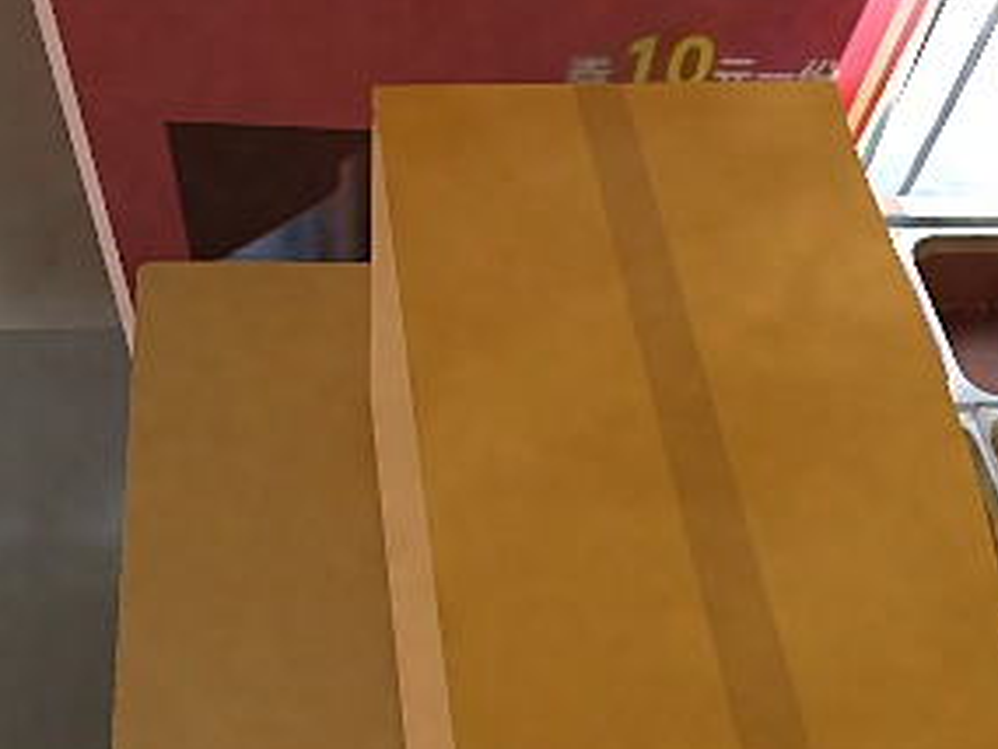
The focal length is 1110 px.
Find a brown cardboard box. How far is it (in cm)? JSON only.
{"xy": [817, 733], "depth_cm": 75.0}
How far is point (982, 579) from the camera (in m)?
0.840
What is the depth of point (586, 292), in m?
0.916
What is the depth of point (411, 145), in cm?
96.7
